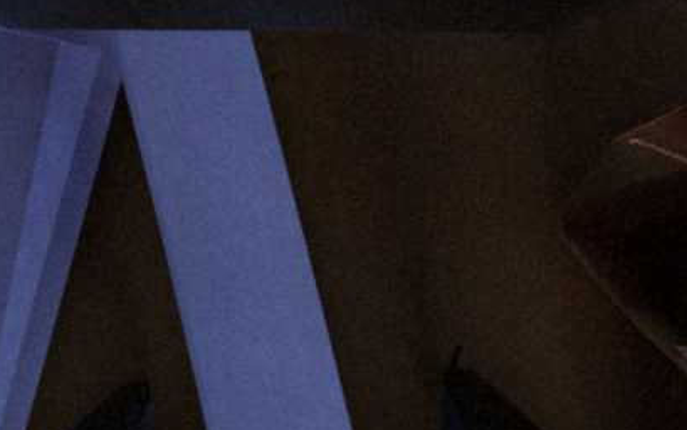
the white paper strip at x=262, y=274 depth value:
12.2 cm
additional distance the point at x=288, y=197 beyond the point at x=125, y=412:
2.3 cm
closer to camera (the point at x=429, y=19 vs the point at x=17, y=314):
the point at x=429, y=19
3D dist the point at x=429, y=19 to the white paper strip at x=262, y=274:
10.0 cm
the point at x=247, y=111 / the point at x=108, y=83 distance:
2.0 cm
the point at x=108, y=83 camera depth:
12.4 cm
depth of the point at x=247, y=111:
12.4 cm
